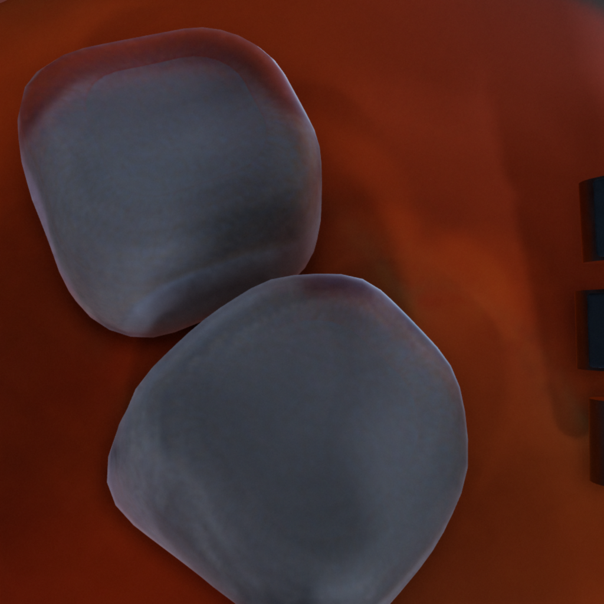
In this image, which is closer: the spot at pixel 516,450 or the spot at pixel 195,414?
Answer: Between the spot at pixel 516,450 and the spot at pixel 195,414, the lens is nearest to the spot at pixel 195,414.
What's the depth to the spot at pixel 389,66?
Answer: From the lens, the spot at pixel 389,66 is about 0.233 m away.
How far is the spot at pixel 89,210 from where the picture was taken?
Answer: The depth at the spot at pixel 89,210 is 0.135 m.
Give me the range from the camera to the spot at pixel 417,296.
Answer: The photo places the spot at pixel 417,296 at a depth of 0.193 m.
Report the point-to-point distance between the spot at pixel 331,364 and the spot at pixel 216,249.
Answer: A straight line from the spot at pixel 331,364 to the spot at pixel 216,249 would be 0.040 m long.
